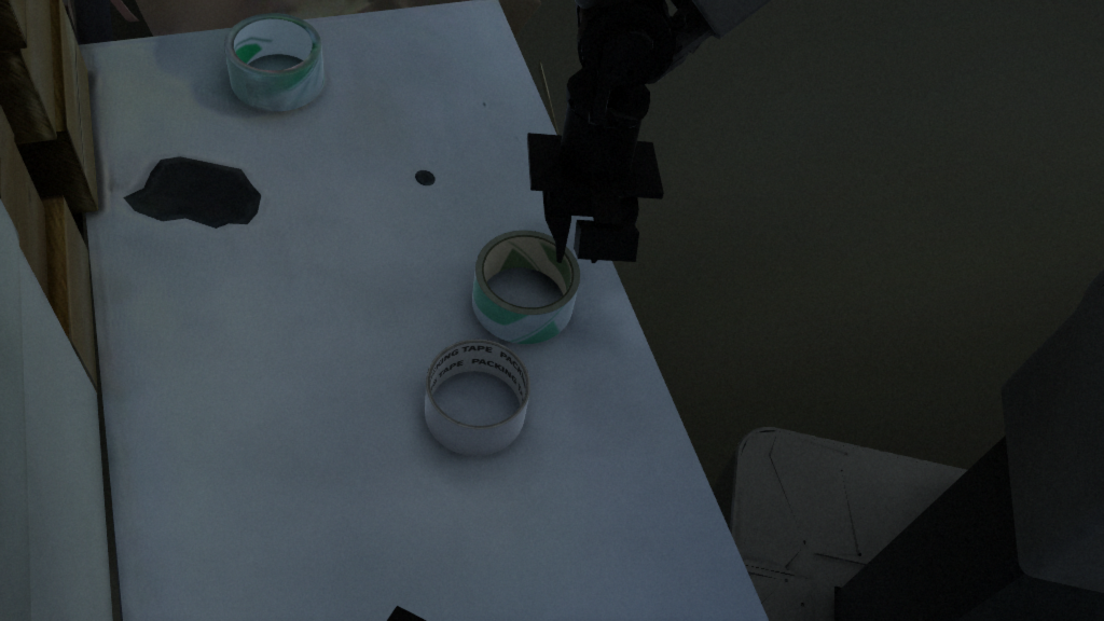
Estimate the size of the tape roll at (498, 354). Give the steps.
True span: about 9.4 cm
Opposite edges: (474, 455), (480, 339)
Span in the image = sqrt((480 - 474)^2 + (455 - 339)^2) = 116 px
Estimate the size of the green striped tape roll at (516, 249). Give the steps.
True span: about 10.1 cm
Opposite edges: (519, 343), (532, 230)
Span in the image = sqrt((532 - 519)^2 + (343 - 230)^2) = 114 px
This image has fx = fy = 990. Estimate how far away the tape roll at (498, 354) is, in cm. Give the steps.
Depth = focal length * true span / span in the image = 990 * 9.4 / 116 = 80.2 cm
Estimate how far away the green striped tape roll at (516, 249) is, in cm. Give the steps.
Depth = focal length * true span / span in the image = 990 * 10.1 / 114 = 87.7 cm
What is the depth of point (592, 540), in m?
0.775
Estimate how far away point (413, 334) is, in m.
0.861
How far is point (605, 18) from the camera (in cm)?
65.3
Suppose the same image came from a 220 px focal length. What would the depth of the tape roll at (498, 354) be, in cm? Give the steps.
Depth = focal length * true span / span in the image = 220 * 9.4 / 116 = 17.8 cm
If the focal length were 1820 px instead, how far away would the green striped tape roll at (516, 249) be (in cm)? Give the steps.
Depth = focal length * true span / span in the image = 1820 * 10.1 / 114 = 161.2 cm
